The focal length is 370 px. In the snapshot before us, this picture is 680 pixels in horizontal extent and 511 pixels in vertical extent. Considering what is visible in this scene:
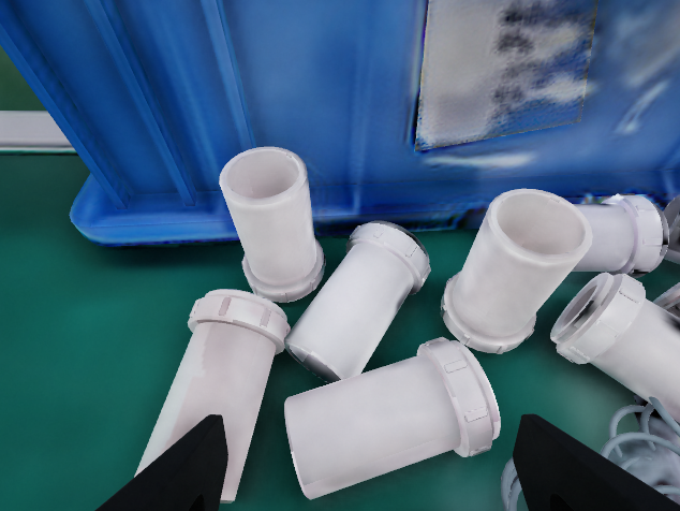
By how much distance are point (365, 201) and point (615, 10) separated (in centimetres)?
9.2

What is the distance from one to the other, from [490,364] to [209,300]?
0.09 metres

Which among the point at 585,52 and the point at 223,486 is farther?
the point at 585,52

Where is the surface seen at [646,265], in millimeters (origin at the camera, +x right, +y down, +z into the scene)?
(102, 3, 121)

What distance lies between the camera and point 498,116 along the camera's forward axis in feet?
0.40

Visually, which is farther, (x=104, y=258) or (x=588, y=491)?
(x=104, y=258)

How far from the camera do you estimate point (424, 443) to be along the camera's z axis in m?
0.09

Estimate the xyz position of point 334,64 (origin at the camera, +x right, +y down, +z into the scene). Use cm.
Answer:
(-0.2, -5.7, 11.0)

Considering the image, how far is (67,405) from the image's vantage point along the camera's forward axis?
11.6 cm

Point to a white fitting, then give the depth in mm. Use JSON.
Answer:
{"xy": [349, 414], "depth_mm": 88}

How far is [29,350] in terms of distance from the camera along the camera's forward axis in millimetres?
127

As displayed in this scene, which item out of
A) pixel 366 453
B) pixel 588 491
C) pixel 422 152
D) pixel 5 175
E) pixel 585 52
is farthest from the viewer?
pixel 5 175

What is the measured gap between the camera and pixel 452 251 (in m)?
0.15

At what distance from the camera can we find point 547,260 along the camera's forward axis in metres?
0.08

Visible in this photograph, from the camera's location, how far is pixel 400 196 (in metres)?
0.14

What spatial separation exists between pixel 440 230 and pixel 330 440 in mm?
96

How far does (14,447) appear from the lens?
0.11 m

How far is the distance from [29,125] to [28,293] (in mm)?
132
